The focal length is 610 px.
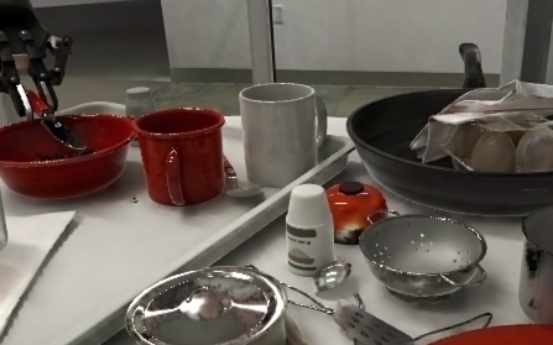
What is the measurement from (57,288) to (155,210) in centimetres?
14.6

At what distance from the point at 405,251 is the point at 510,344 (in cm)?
14.4

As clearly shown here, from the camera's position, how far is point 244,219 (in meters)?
0.535

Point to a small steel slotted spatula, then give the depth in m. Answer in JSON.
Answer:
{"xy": [349, 308], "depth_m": 0.436}

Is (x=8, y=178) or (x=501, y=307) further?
(x=8, y=178)

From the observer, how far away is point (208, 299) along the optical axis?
40.5cm

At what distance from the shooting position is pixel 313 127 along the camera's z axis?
0.656 m

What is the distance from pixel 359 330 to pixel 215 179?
26.8cm

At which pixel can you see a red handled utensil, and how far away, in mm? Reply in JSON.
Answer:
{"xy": [64, 131], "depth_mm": 641}

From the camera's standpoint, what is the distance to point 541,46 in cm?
207.3

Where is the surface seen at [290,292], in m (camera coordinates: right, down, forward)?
(0.011, 0.094, 0.478)

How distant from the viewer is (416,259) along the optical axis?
19.38 inches

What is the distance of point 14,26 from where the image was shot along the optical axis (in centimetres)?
75.3

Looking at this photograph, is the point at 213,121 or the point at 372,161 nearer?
the point at 372,161

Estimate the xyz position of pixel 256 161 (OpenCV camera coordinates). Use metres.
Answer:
(-0.020, -0.012, 0.655)

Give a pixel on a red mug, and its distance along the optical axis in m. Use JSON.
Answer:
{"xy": [181, 166], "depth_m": 0.607}

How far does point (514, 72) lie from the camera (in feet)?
4.094

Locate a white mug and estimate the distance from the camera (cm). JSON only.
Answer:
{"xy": [274, 139], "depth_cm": 63.7}

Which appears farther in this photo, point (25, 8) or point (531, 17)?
point (531, 17)

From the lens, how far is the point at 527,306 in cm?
40.6

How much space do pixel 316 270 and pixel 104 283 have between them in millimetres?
168
